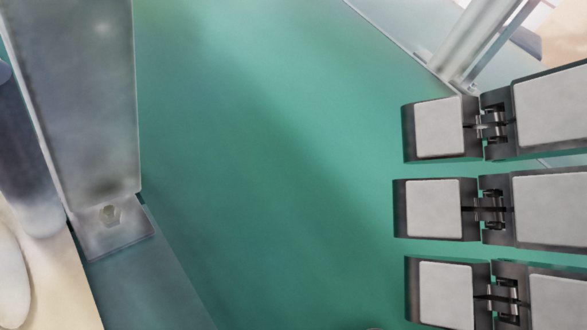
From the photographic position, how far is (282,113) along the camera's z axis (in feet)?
0.958

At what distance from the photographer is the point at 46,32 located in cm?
10.7

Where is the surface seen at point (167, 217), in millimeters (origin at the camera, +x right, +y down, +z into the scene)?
(-75, 31, 198)

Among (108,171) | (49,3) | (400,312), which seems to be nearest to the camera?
(49,3)

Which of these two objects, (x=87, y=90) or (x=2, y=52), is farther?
(x=2, y=52)

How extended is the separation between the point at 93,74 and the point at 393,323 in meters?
0.202

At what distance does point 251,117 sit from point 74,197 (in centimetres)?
14.4

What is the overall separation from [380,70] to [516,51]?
1.268 feet

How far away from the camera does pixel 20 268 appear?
14.7cm

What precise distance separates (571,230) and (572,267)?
2.6cm

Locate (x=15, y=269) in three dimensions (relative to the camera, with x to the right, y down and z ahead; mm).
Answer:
(-121, 46, 145)

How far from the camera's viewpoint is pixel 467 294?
5.38 inches

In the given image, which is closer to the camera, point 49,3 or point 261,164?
point 49,3

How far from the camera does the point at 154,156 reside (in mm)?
222

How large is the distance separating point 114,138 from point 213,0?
287 mm

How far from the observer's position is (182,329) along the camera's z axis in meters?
0.162

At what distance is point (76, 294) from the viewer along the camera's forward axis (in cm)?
15.4

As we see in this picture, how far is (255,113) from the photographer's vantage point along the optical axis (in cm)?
28.1

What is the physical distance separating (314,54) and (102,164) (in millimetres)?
273

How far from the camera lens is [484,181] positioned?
149 mm

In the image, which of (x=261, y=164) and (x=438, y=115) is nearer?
(x=438, y=115)

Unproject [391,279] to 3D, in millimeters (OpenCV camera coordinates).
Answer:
(65, 75, 218)

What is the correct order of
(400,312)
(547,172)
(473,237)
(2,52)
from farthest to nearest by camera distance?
(2,52) → (400,312) → (473,237) → (547,172)
